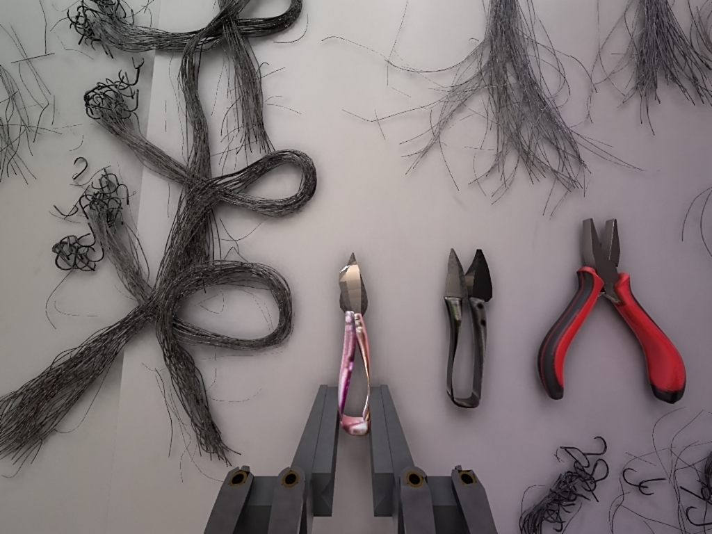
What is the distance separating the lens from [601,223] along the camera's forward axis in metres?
0.18

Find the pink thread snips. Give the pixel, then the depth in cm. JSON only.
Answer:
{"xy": [359, 302], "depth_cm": 15.2}

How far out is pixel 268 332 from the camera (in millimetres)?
171

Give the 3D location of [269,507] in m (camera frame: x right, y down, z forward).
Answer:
(-0.030, 0.084, 0.087)

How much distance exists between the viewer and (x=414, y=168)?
17.8 centimetres

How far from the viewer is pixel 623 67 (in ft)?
0.60

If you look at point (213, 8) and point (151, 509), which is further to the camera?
point (213, 8)

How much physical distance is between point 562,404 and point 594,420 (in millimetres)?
23

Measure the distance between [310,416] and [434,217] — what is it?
14.4cm

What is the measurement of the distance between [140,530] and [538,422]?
27.0 centimetres

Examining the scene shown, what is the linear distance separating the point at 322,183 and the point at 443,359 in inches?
5.79

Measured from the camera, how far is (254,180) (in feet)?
0.58

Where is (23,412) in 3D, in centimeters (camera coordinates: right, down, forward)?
(-23.4, 10.2, 17.6)

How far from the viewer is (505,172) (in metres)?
0.18

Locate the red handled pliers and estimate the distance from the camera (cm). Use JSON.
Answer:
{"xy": [550, 355], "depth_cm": 15.7}

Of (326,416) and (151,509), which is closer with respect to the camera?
(326,416)

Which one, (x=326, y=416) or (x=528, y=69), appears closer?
(x=326, y=416)

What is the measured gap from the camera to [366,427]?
0.468 ft

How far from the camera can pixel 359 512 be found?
0.534ft

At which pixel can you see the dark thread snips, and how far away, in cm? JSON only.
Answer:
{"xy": [480, 274], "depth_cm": 16.8}
